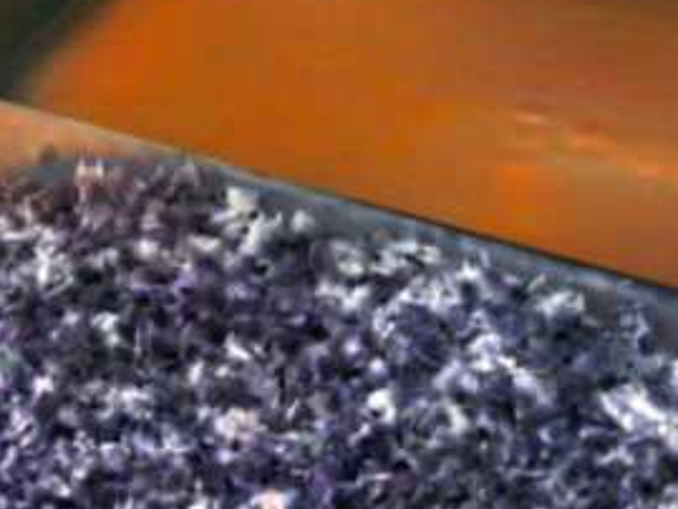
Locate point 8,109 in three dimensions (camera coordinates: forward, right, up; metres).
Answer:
(1.076, -0.080, 0.035)

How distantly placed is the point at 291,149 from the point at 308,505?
1.932ft

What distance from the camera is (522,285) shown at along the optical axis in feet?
3.348

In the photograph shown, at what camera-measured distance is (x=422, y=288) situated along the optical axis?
102.0 centimetres

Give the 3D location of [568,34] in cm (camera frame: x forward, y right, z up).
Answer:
(163.7, 8.4, 8.1)

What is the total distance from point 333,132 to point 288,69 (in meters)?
0.045

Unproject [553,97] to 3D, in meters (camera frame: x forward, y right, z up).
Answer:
(1.605, 0.077, 0.057)

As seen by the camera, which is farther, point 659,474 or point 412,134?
point 412,134

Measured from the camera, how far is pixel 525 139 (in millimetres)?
1585

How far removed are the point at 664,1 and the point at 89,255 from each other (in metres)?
0.626

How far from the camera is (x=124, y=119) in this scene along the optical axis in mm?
1613

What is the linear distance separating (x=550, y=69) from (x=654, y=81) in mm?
39

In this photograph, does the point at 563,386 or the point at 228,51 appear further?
the point at 228,51

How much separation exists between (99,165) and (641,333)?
14.7cm

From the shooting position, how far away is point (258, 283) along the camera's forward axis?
40.88 inches

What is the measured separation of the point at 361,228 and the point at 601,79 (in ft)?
1.919

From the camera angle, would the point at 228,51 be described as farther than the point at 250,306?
Yes

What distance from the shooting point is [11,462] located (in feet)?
3.380

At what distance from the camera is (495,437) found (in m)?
1.005

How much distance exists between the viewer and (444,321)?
1.017m

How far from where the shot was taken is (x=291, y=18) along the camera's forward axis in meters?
1.658
